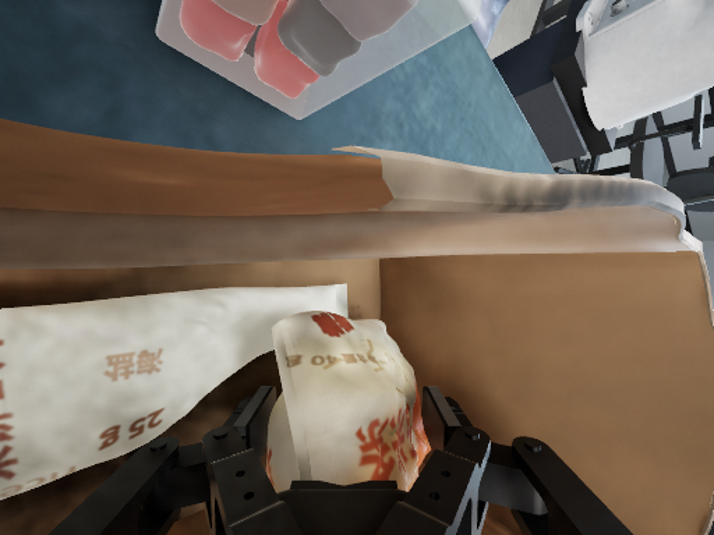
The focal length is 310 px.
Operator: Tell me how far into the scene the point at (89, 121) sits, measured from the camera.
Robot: approx. 13 centimetres
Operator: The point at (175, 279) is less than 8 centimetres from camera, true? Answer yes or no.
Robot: no
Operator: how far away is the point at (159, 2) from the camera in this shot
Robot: approx. 14 centimetres
